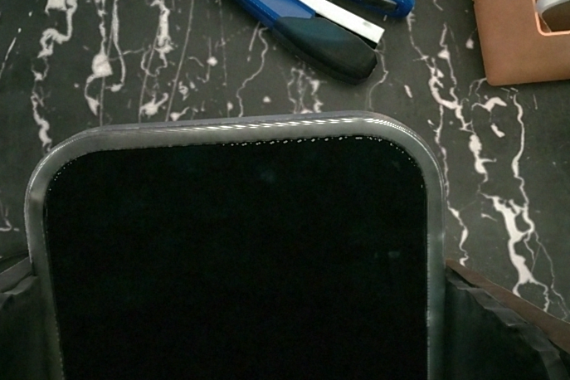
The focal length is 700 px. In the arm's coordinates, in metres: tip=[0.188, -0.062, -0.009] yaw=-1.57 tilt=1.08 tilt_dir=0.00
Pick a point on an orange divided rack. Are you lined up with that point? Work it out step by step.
Orange divided rack: at (499, 24)
Going straight down, the gripper lands at: (241, 271)
Error right in the picture ≈ 0.176 m
Error up in the picture ≈ 0.189 m
Picture right, in the arm's axes = (cos(yaw), sin(yaw)) = (cos(-1.57), sin(-1.57)) = (0.001, -1.000)
Picture up, in the arm's axes = (-sin(yaw), cos(yaw)) = (1.000, 0.001)
Move = error right × picture right + error up × picture up = 0.176 × (0.001, -1.000) + 0.189 × (1.000, 0.001) = (0.189, -0.176) m
New position = tip + move = (0.188, -0.062) + (0.189, -0.176) = (0.377, -0.238) m
Distance to move = √(0.189² + (-0.176)²) = 0.258 m
Lined up (within 0.02 m)? 0.258 ≥ 0.02, so no
